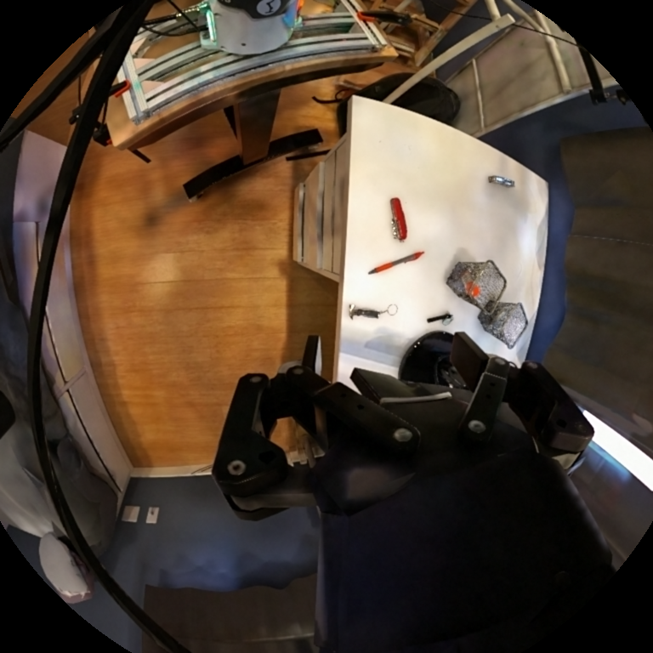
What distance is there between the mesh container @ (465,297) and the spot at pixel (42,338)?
Approx. 1560 mm
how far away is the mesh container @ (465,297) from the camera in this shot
Approx. 537 mm
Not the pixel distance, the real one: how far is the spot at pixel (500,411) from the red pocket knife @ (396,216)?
Approx. 430 mm
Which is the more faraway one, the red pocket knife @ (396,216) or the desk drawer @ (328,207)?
The desk drawer
